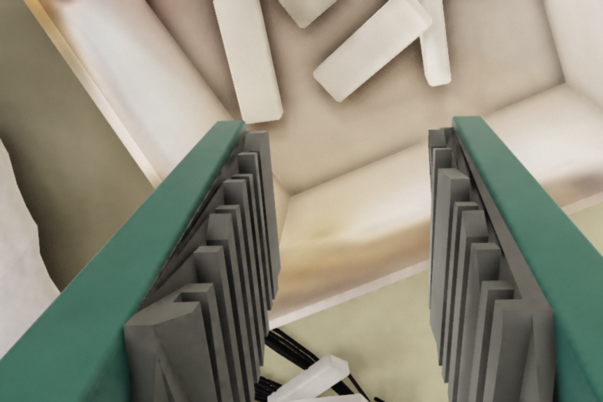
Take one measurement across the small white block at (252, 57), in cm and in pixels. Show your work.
Real size ~ 1.1 cm
Edge pixels: (228, 63), (270, 54)
Size in pixels = sqrt((270 - 228)**2 + (63 - 54)**2) = 43 px
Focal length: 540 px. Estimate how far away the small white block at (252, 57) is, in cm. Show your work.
Depth = focal length * real size / size in pixels = 540 * 1.1 / 43 = 13.8 cm
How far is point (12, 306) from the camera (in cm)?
14.1
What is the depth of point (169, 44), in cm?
13.8
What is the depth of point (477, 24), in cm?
14.0
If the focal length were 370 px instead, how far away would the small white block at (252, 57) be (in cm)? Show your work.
Depth = focal length * real size / size in pixels = 370 * 1.1 / 43 = 9.5 cm
